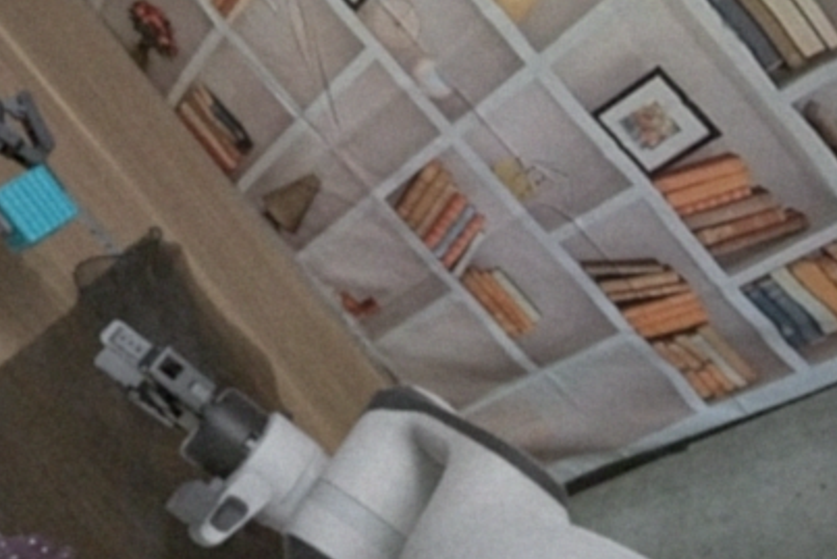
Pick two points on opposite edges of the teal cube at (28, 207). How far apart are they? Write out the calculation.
Real span ~ 5.7 cm
Endpoints: (11, 181), (47, 236)
Span in the image = sqrt((47 - 11)**2 + (236 - 181)**2) = 66 px
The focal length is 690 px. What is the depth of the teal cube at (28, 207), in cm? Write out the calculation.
Distance from the camera = focal length * real span / span in the image = 690 * 5.7 / 66 = 59.6 cm
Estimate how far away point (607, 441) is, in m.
1.09
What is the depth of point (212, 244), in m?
1.05
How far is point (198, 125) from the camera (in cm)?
110.5
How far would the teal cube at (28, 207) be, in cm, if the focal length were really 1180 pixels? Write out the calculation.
Distance from the camera = focal length * real span / span in the image = 1180 * 5.7 / 66 = 101.9 cm
